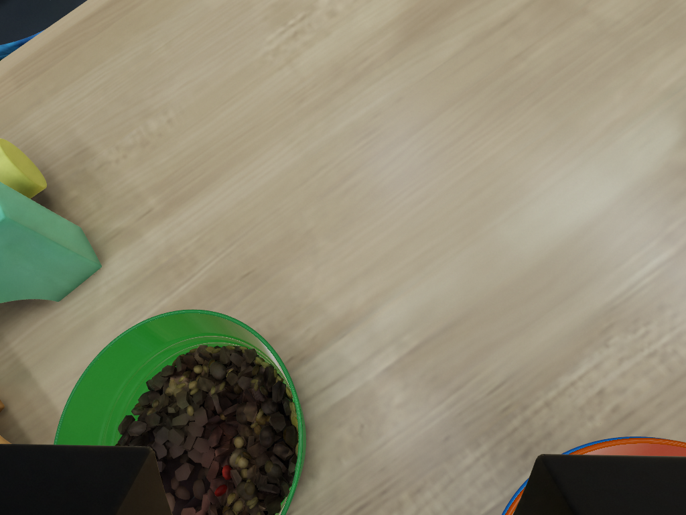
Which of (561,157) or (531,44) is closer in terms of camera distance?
(561,157)

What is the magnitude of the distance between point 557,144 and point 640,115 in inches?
1.82

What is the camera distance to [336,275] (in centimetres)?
28.3

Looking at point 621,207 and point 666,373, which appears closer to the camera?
point 666,373

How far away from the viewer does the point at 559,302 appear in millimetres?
252

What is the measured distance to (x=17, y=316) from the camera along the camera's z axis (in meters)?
0.321

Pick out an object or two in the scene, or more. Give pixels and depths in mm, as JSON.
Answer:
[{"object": "green bowl", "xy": [84, 408], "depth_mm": 245}]

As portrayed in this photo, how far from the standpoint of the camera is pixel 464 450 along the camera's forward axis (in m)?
0.239

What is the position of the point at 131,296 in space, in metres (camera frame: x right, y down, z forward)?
(-0.129, 0.024, 0.308)

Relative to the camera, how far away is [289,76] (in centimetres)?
33.9

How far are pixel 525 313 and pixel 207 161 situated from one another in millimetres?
216

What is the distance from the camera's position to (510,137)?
289mm

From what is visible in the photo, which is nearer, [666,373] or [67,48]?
[666,373]

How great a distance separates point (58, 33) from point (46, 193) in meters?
0.149

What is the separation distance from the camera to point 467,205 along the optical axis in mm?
280

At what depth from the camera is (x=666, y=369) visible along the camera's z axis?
0.232m

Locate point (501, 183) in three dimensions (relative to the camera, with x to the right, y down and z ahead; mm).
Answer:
(88, -41, 280)

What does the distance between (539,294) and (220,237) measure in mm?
185
